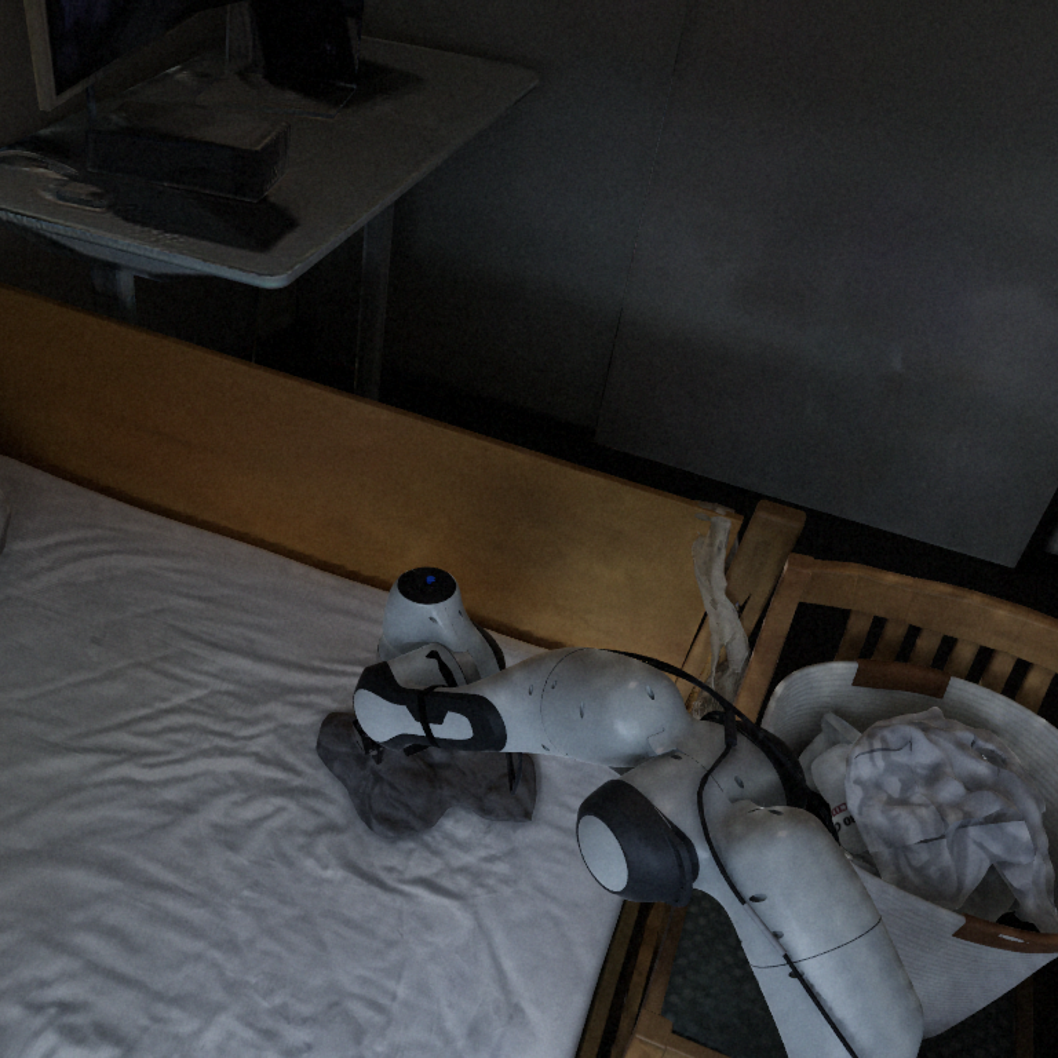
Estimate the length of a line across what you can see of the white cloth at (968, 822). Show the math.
Actual span ≈ 21.4 cm
Endpoints: (862, 837), (1042, 813)
Apparent span = sqrt((1042 - 862)^2 + (837 - 813)^2) = 182 px
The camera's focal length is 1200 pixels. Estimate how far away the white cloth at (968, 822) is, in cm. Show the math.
Distance = focal length * actual span / apparent span = 1200 * 21.4 / 182 = 141.1 cm
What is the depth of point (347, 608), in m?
2.080
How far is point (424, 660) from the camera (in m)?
1.355
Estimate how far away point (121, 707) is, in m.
1.863
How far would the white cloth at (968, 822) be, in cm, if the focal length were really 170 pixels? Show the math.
Distance = focal length * actual span / apparent span = 170 * 21.4 / 182 = 20.0 cm
